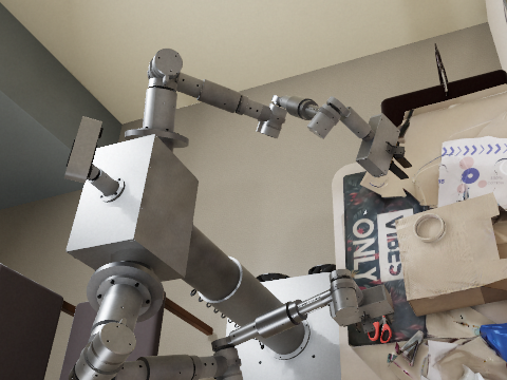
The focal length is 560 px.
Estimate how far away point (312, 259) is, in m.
2.655
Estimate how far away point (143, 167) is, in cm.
131.6
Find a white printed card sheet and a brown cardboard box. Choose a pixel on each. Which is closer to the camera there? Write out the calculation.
White printed card sheet: at (486, 152), depth ≈ 172.0 cm
Brown cardboard box: at (427, 280), depth ≈ 147.3 cm
Comparison: 147.3 < 172.0
Closer: brown cardboard box
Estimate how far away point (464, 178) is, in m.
1.717
